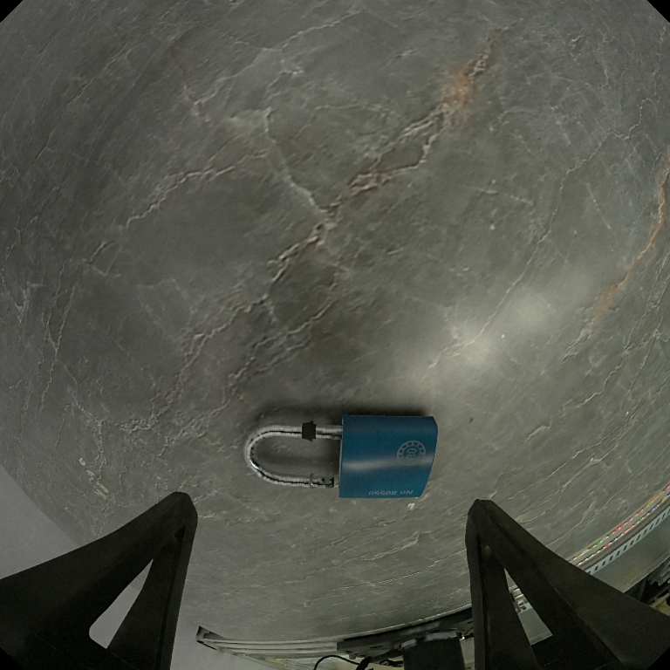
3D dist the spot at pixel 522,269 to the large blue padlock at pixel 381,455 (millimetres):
83
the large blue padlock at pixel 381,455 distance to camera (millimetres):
106
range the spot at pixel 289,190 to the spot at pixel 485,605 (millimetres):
141
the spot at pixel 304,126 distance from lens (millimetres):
82
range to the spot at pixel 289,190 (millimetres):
89
